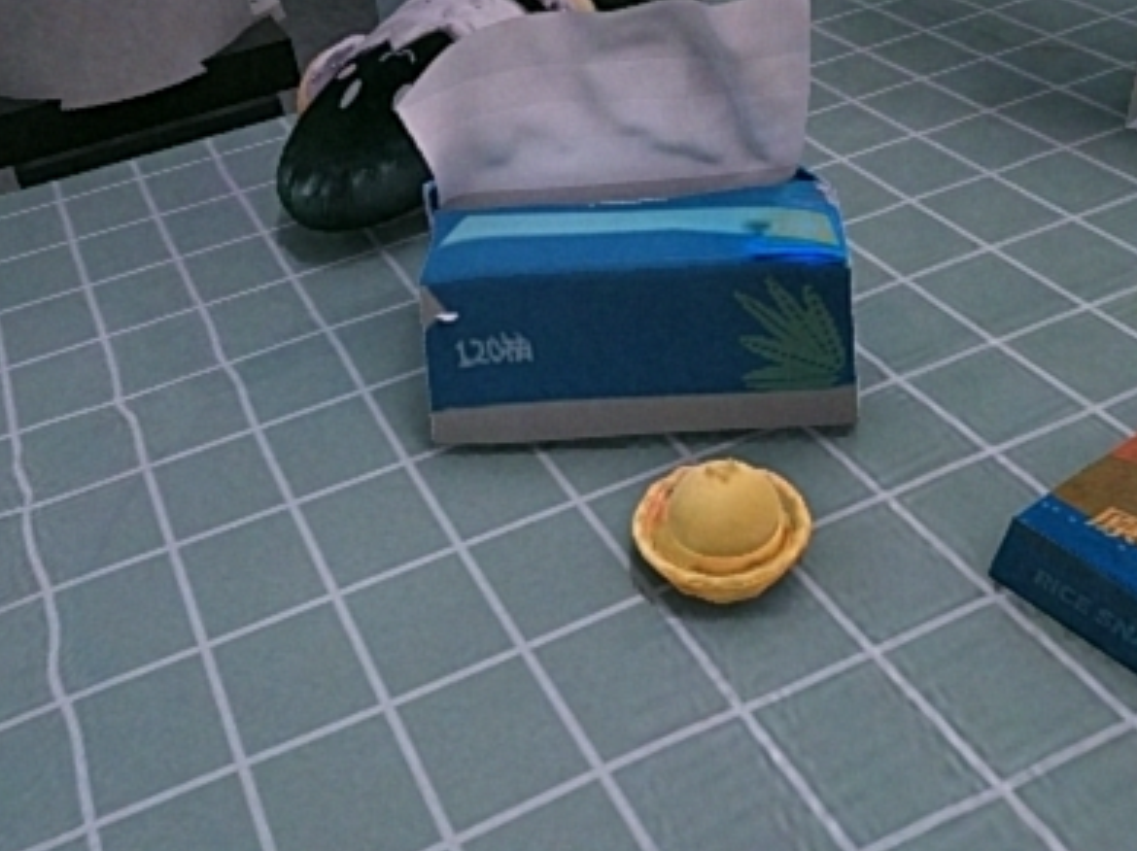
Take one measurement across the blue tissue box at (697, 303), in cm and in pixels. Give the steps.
Actual size ~ 12.6 cm
Edge pixels: (422, 314), (854, 297)
Size in pixels = sqrt((854 - 422)**2 + (314 - 297)**2) = 432 px
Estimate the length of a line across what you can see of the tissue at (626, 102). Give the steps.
Actual size ~ 11.5 cm
Edge pixels: (407, 128), (810, 81)
Size in pixels = sqrt((810 - 407)**2 + (128 - 81)**2) = 406 px
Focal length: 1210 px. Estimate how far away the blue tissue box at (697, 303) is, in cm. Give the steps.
Distance = focal length * actual size / size in pixels = 1210 * 12.6 / 432 = 35.3 cm
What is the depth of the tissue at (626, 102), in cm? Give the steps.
Distance = focal length * actual size / size in pixels = 1210 * 11.5 / 406 = 34.3 cm
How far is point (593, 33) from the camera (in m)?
0.344
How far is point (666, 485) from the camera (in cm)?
34.4
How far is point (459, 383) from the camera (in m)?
0.373
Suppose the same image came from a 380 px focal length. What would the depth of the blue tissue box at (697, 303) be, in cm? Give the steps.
Distance = focal length * actual size / size in pixels = 380 * 12.6 / 432 = 11.1 cm
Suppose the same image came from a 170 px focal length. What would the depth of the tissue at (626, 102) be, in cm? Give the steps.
Distance = focal length * actual size / size in pixels = 170 * 11.5 / 406 = 4.8 cm
